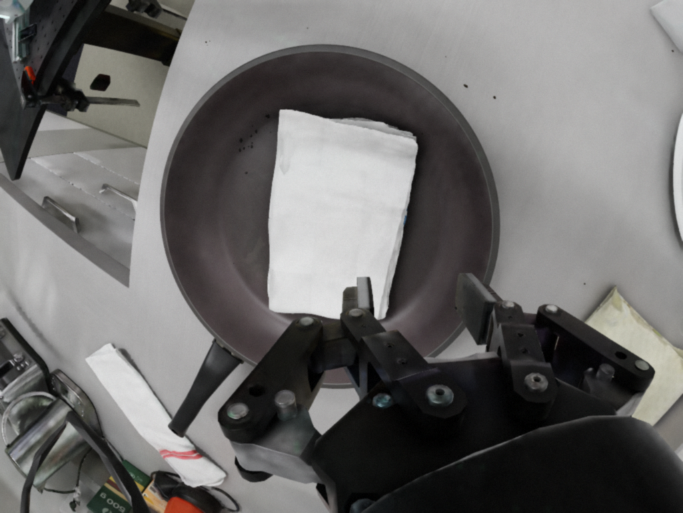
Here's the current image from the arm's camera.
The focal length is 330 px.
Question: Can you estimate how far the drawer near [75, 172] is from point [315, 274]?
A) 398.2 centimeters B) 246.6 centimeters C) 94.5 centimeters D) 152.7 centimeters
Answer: C

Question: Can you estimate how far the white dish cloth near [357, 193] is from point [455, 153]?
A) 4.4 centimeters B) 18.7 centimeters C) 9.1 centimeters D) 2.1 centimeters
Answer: C

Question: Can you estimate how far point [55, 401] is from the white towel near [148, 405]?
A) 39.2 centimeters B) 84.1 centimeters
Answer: A

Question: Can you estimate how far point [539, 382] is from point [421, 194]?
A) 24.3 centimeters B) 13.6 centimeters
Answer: A

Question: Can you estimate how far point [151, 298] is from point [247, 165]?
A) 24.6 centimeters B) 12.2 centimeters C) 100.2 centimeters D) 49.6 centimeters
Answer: A

